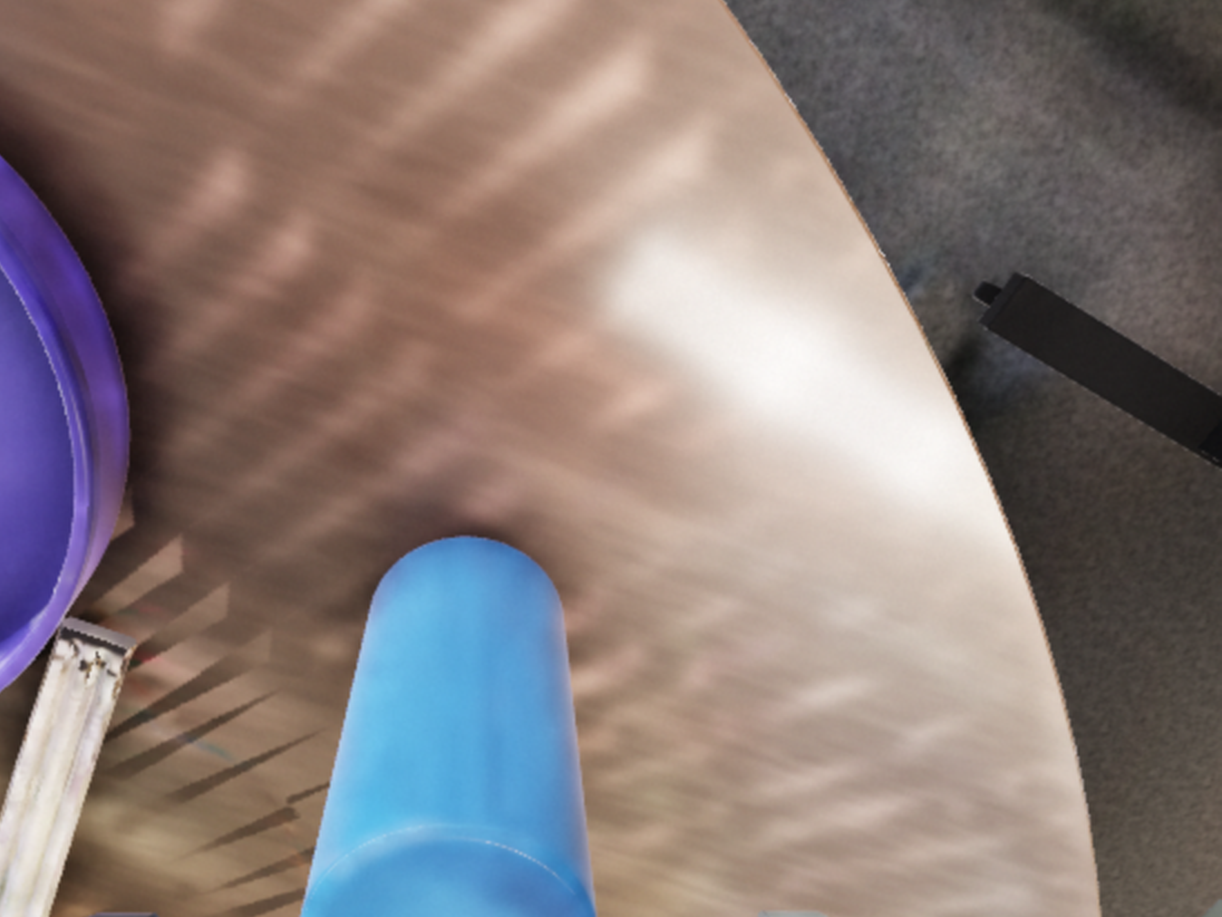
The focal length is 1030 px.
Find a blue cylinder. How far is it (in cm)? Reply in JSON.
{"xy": [442, 915], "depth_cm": 9.8}
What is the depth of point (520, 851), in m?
0.095
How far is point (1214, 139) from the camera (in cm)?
117.5
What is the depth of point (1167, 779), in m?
1.518
